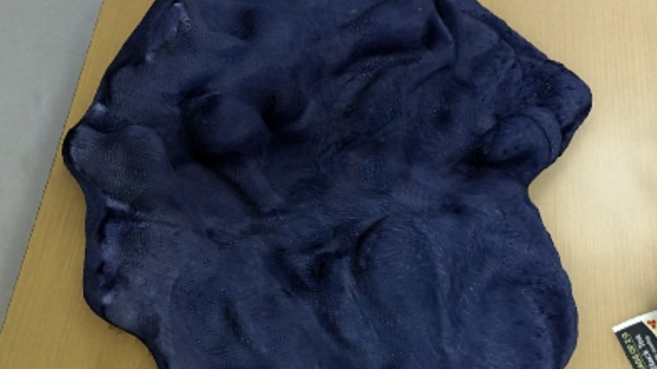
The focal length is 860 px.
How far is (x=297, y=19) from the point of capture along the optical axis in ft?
2.459

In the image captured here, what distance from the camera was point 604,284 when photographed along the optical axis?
2.187 ft

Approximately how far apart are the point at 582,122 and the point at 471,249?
178 millimetres

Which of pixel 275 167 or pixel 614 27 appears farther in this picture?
pixel 614 27

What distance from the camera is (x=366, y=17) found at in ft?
2.415

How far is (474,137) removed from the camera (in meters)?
0.725

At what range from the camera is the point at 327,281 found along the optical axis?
2.056 feet

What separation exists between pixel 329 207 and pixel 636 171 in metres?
0.267

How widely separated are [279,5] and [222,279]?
0.252m

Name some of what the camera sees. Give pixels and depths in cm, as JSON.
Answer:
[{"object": "navy blue cloth", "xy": [346, 182], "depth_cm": 72.7}, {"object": "tea packet", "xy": [647, 341], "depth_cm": 63.3}]

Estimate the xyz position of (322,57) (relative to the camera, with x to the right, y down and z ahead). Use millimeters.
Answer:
(-4, -109, 755)

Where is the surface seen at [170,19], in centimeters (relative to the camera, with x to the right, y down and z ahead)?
(-12.7, -13.4, 72.4)

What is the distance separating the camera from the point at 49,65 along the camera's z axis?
86.4cm

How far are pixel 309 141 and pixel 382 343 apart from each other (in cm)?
18.6

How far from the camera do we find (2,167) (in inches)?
30.79

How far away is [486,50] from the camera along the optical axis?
0.743 m
